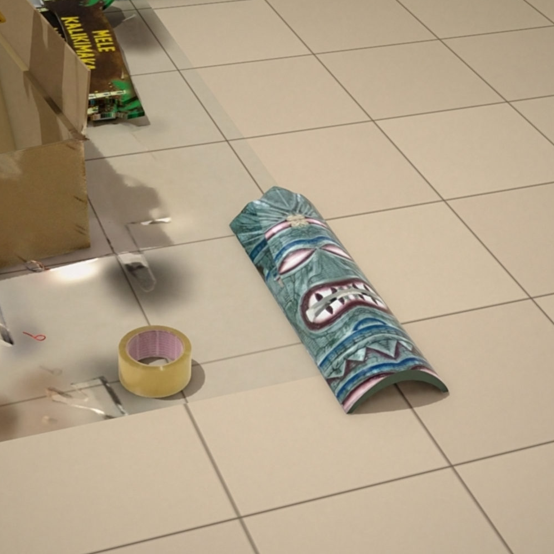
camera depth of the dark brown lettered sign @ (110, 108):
2.38m.
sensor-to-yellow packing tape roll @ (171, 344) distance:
1.81m.
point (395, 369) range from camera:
1.75m.
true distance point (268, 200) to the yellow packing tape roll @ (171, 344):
0.38m.
